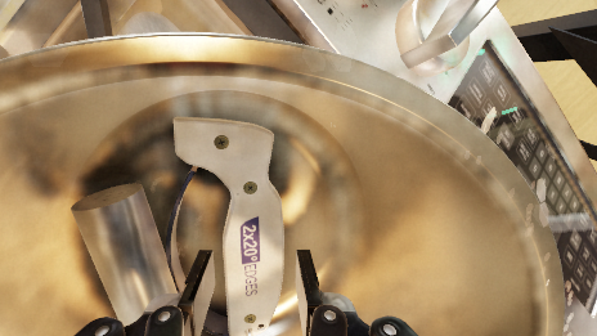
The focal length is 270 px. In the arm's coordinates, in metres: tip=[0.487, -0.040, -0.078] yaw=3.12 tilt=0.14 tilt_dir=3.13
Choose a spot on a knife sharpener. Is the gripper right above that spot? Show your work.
Knife sharpener: pixel (260, 256)
Spot straight below the gripper: (253, 255)
Error right in the picture ≈ 0.004 m
Error up in the picture ≈ -0.001 m
Picture right, in the arm's axes = (cos(yaw), sin(yaw)) = (cos(3.12), sin(3.12)) = (-1.000, 0.022)
Picture up, in the arm's axes = (-sin(yaw), cos(yaw)) = (-0.022, -1.000)
Move = error right * picture right + error up * picture up = 0.004 * (-1.000, 0.022) + (-0.001) * (-0.022, -1.000) = (-0.004, 0.001) m
Target = tip + move = (0.487, -0.040) + (-0.004, 0.001) = (0.483, -0.039) m
Distance to move = sqrt((-0.004)^2 + 0.001^2) = 0.004 m
Lined up (within 0.02 m)? 0.004 < 0.02, so yes
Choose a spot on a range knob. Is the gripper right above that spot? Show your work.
Range knob: pixel (418, 25)
Spot straight below the gripper: (253, 255)
Error right in the picture ≈ 0.100 m
Error up in the picture ≈ 0.126 m
Picture right, in the arm's axes = (cos(yaw), sin(yaw)) = (cos(3.12), sin(3.12)) = (-1.000, 0.022)
Picture up, in the arm's axes = (-sin(yaw), cos(yaw)) = (-0.022, -1.000)
Move = error right * picture right + error up * picture up = 0.100 * (-1.000, 0.022) + 0.126 * (-0.022, -1.000) = (-0.103, -0.124) m
Target = tip + move = (0.487, -0.040) + (-0.103, -0.124) = (0.384, -0.164) m
Distance to move = sqrt((-0.103)^2 + (-0.124)^2) = 0.161 m
Lined up (within 0.02 m)? 0.161 >= 0.02, so no
